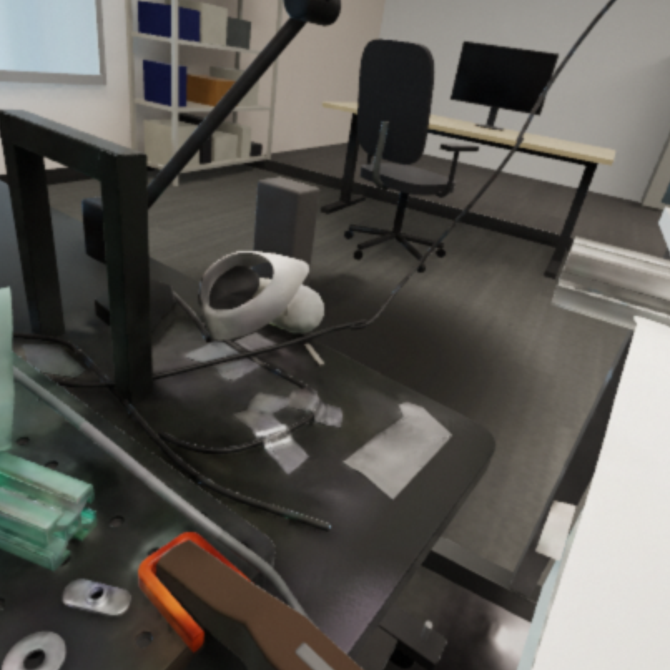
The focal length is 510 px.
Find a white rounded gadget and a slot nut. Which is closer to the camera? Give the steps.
White rounded gadget: at (243, 308), depth ~ 38.0 cm
Slot nut: at (108, 605), depth ~ 19.1 cm
Depths: 19.1 < 38.0
Answer: slot nut
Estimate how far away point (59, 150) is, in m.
0.271
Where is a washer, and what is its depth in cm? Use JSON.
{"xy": [50, 665], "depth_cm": 17.1}
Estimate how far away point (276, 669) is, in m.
0.157
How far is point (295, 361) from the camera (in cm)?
38.6
